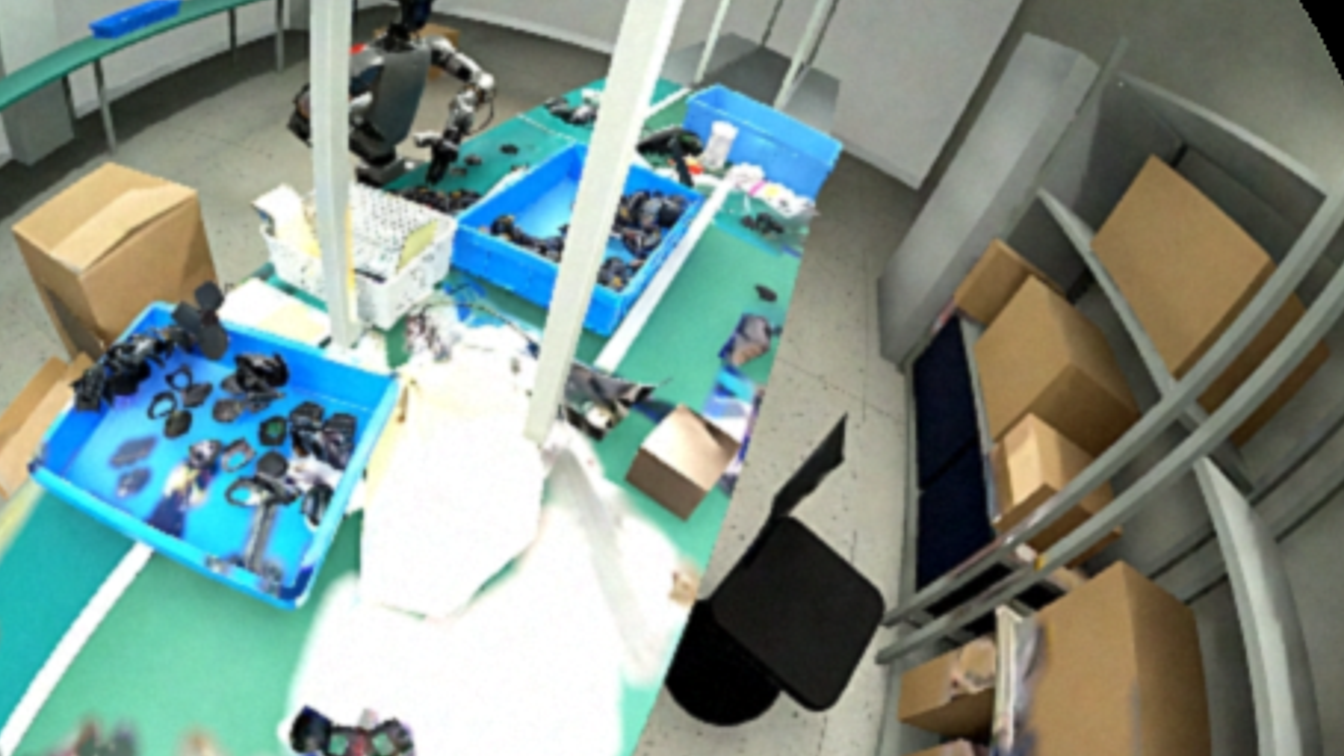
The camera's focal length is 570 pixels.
The small carton @ (x=689, y=468) measures 124 mm across.
The white paper @ (x=444, y=476) and the blue bin @ (x=140, y=503) are 510 mm apart.
